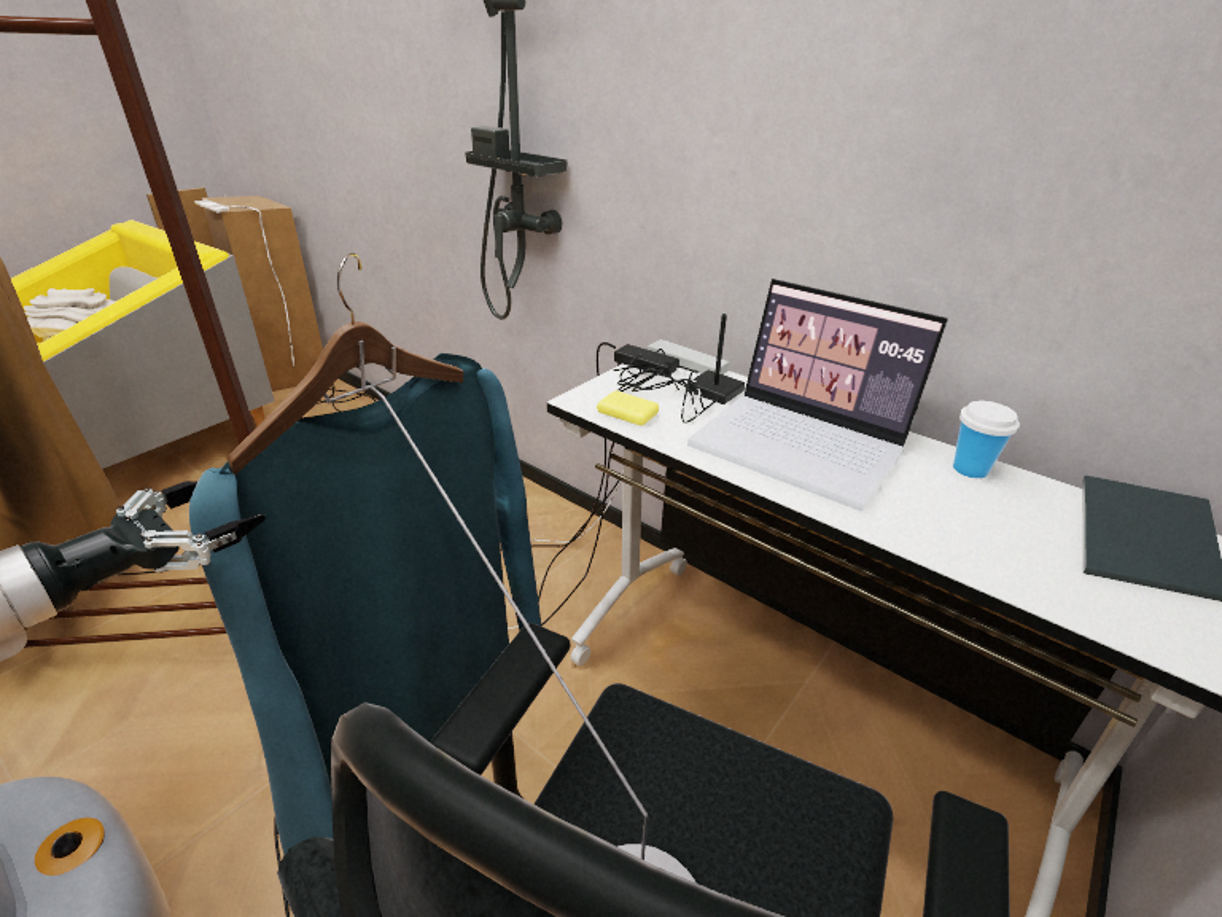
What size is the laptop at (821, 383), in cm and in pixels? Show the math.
Real span: about 33.6 cm
Opposite edges: (752, 357), (914, 418)
Span in the image = sqrt((914 - 752)^2 + (418 - 357)^2) = 173 px
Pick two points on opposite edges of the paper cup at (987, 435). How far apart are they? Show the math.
Real span: about 13.8 cm
Opposite edges: (981, 479), (992, 403)
Span in the image = sqrt((992 - 981)^2 + (479 - 403)^2) = 77 px
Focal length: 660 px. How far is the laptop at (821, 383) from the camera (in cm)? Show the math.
Distance from the camera = focal length * real span / span in the image = 660 * 33.6 / 173 = 128.2 cm
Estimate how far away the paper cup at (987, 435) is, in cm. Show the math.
Distance from the camera = focal length * real span / span in the image = 660 * 13.8 / 77 = 118.3 cm
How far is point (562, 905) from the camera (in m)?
0.260
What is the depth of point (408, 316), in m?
2.589
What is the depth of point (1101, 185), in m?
1.108
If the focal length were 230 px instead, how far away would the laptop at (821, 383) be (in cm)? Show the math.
Distance from the camera = focal length * real span / span in the image = 230 * 33.6 / 173 = 44.7 cm
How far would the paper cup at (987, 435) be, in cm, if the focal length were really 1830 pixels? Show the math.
Distance from the camera = focal length * real span / span in the image = 1830 * 13.8 / 77 = 328.0 cm
